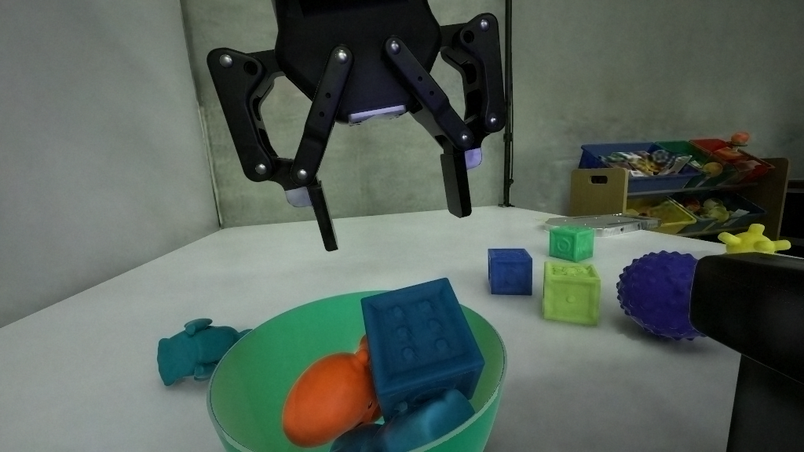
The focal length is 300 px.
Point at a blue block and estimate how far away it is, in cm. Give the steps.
Position in the image: (424, 335)
Opposite edges: (370, 361), (472, 333)
Size in the image = sqrt((472 - 370)^2 + (361 - 333)^2) = 106 px
Physical size: about 5.3 cm
Distance from the camera = focal length * physical size / size in the image = 300 * 5.3 / 106 = 15.0 cm
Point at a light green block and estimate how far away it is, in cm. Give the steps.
Position in the image: (564, 287)
Opposite edges: (569, 322), (573, 262)
Size in the image = sqrt((573 - 569)^2 + (322 - 262)^2) = 60 px
Physical size: about 7.3 cm
Distance from the camera = focal length * physical size / size in the image = 300 * 7.3 / 60 = 36.5 cm
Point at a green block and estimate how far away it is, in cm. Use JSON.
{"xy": [564, 242], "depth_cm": 55.7}
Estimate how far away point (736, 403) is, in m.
0.081
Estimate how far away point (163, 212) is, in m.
0.811
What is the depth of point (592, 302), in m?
0.326
